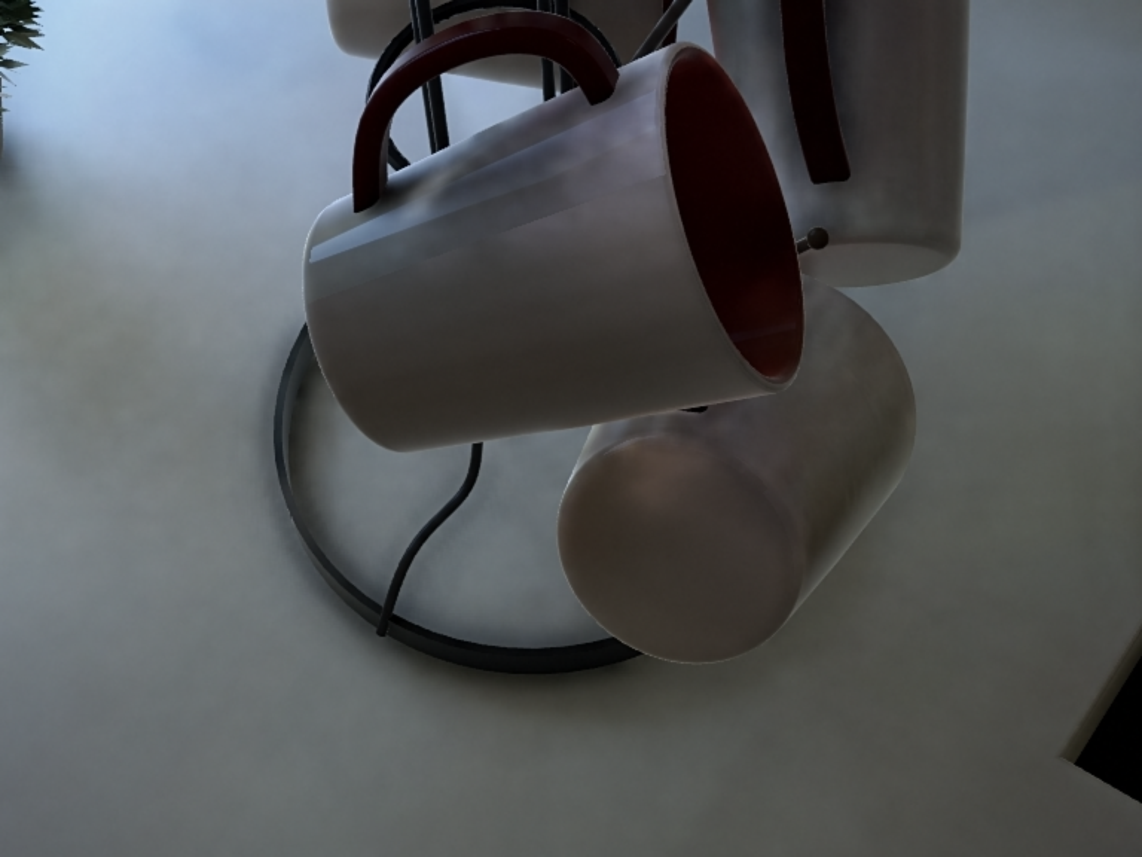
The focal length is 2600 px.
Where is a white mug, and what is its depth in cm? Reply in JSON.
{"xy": [687, 292], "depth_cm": 60.2}
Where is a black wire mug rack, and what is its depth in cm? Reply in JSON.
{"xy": [431, 643], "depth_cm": 87.3}
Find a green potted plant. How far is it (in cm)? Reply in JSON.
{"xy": [11, 21], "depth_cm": 94.7}
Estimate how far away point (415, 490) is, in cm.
91.7
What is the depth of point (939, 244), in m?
0.795
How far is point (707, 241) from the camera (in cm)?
68.6
